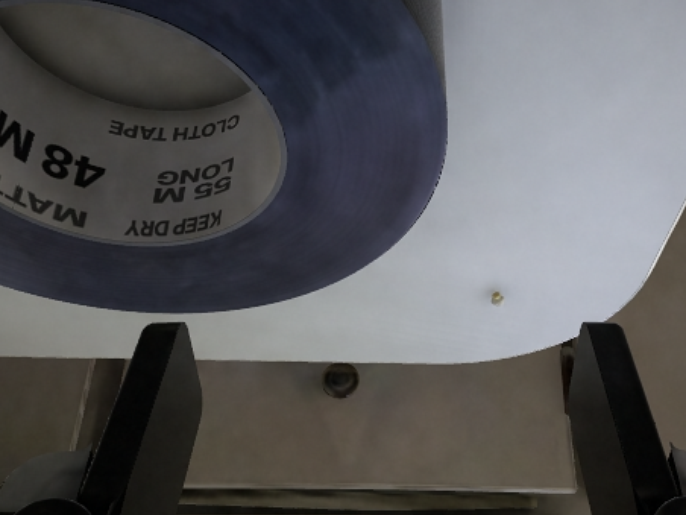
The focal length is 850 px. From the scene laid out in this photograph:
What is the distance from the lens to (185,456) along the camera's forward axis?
0.473 feet

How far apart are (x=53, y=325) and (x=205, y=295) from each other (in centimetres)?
14.1

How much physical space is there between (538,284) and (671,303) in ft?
1.956

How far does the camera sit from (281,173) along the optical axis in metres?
0.203

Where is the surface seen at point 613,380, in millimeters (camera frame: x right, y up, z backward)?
(41, -19, -126)

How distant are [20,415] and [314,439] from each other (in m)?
0.267

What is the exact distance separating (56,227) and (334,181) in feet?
0.247

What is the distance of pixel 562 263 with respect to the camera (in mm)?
315

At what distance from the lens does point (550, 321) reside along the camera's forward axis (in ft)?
1.151

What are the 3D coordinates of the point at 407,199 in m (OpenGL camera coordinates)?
(0.016, 0.014, -0.210)

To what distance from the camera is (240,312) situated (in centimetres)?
35.1

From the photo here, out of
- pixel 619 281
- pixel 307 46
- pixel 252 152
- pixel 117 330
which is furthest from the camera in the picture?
pixel 117 330

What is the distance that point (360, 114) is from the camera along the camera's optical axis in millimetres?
186

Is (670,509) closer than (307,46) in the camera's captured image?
Yes

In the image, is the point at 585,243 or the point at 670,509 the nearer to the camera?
the point at 670,509

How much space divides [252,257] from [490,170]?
87mm

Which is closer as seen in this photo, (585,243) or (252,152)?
(252,152)

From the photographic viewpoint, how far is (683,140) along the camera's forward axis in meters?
0.257

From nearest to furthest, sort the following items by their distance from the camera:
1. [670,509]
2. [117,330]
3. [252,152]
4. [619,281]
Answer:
1. [670,509]
2. [252,152]
3. [619,281]
4. [117,330]

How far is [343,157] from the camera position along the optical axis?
0.648 feet

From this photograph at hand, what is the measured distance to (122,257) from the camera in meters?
0.235

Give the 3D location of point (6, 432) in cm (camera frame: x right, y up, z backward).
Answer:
(-29.9, -15.5, -78.0)

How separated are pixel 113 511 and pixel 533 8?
0.539 feet
